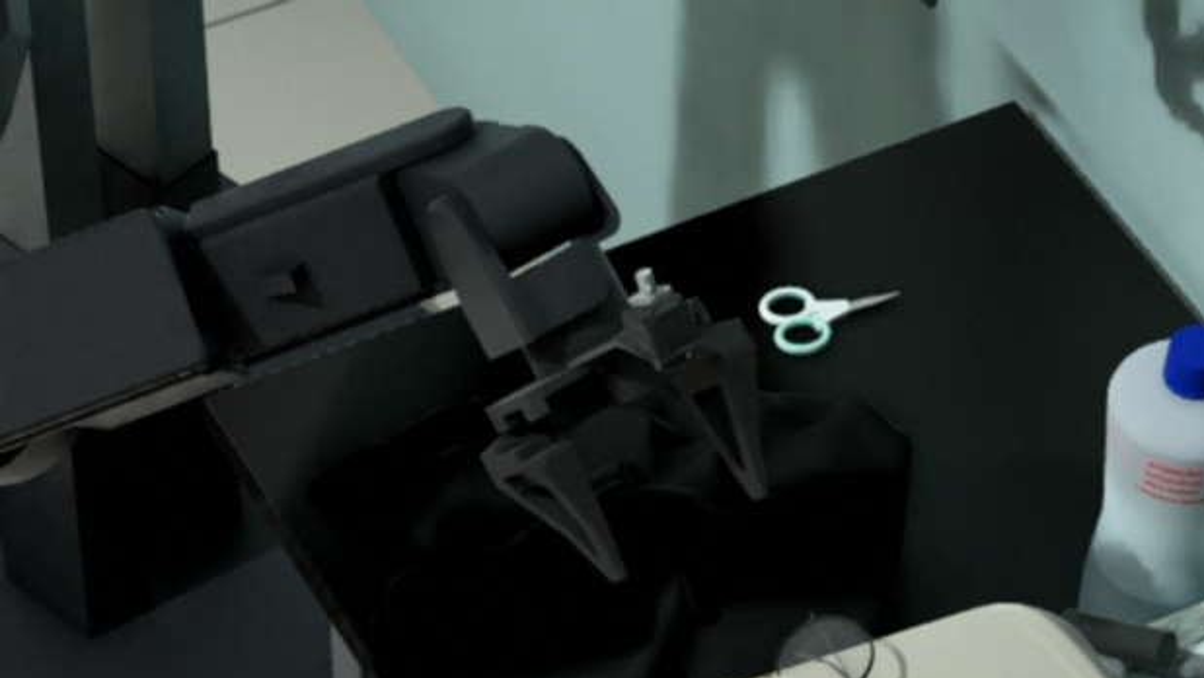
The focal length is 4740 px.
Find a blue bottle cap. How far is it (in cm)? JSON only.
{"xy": [1193, 345], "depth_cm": 241.1}
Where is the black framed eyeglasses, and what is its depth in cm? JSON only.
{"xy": [827, 649], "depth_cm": 230.6}
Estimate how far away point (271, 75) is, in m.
3.878
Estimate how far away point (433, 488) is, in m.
2.634
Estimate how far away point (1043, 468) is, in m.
2.686
